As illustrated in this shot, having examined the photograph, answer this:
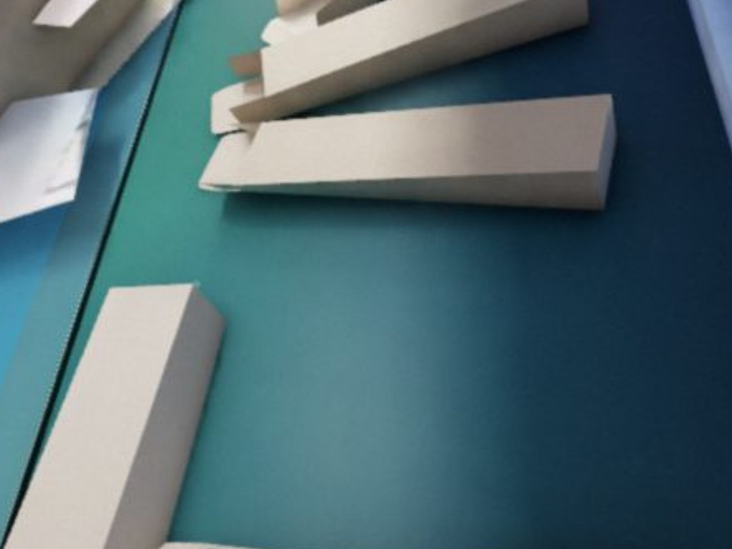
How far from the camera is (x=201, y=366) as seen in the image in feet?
1.80

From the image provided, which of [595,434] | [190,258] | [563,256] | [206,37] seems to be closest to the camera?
[595,434]

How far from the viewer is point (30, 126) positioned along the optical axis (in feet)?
2.33

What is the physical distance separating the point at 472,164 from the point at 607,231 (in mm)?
95

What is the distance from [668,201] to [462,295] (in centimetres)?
14.1

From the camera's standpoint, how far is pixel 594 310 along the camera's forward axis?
515 mm

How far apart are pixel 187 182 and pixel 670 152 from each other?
1.213ft

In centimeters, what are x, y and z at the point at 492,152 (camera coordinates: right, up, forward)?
(8.1, 8.0, 55.8)

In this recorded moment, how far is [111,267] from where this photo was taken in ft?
2.14

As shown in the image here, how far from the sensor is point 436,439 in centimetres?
48.8

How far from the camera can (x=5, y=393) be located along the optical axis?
1.930 feet

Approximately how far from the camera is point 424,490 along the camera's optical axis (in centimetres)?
47.0

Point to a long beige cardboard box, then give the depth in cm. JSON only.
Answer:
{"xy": [134, 391], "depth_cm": 50.8}

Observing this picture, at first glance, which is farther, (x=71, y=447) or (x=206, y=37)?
(x=206, y=37)

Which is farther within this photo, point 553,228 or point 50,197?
point 50,197

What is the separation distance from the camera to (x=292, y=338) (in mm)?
560

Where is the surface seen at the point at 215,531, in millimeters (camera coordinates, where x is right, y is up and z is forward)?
(-89, -153, 485)

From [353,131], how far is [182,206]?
6.42 inches
